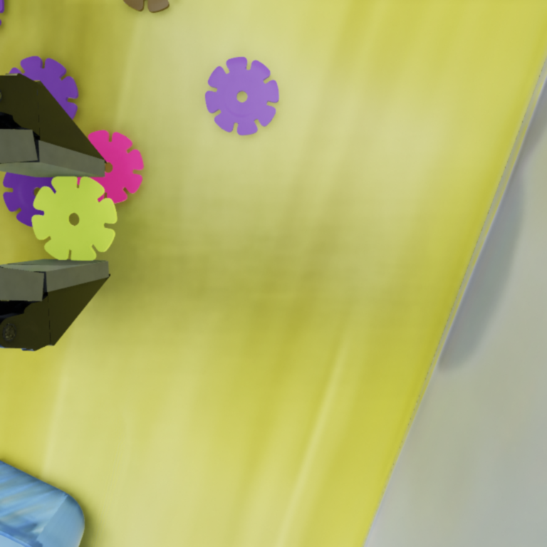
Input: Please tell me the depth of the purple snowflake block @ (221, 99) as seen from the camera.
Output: 184 mm
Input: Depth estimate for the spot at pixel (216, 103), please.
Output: 185 mm
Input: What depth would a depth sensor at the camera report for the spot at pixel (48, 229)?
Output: 154 mm
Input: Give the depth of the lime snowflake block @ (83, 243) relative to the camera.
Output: 153 mm
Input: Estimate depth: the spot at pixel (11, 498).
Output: 197 mm
